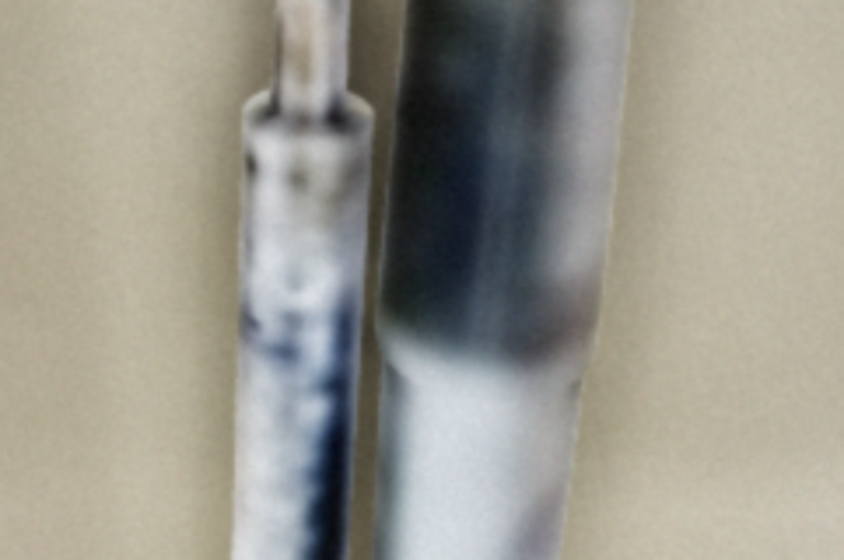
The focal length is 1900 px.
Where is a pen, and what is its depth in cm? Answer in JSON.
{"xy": [330, 162], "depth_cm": 15.7}
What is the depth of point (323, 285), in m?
0.16
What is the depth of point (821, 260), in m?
0.17
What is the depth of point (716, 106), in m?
0.17
